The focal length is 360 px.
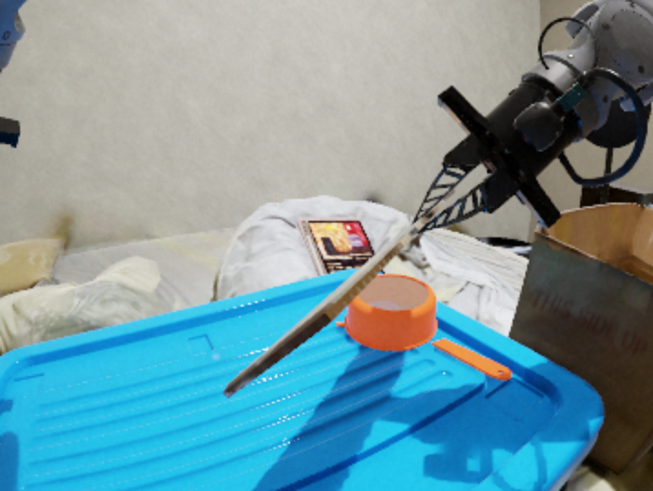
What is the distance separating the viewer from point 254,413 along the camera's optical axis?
33.9 centimetres

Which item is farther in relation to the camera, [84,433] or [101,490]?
[84,433]

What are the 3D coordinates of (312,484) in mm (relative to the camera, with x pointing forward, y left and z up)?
(258, 16, -197)

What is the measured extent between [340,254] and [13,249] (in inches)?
45.98

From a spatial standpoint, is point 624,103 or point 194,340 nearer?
point 624,103

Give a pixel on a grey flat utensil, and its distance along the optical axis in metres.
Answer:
[298, 333], 0.142 metres

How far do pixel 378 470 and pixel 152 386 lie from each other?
271 millimetres

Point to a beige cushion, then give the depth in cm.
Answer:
(20,263), 89.5 cm

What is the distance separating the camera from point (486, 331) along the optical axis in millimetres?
453

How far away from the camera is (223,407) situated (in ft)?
1.12

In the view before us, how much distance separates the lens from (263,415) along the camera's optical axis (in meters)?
0.34

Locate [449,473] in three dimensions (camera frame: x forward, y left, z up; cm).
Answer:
(25.7, -10.1, -19.6)

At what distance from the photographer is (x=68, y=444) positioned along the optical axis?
0.26 m

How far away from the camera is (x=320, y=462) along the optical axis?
0.895 ft

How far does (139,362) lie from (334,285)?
34.5cm

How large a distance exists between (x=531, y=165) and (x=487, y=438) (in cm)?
25.3

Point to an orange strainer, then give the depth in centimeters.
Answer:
(404, 318), 42.3 centimeters

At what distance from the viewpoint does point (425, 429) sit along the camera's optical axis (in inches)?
12.30

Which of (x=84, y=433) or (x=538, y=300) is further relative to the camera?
(x=538, y=300)

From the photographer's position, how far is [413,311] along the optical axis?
0.43 m
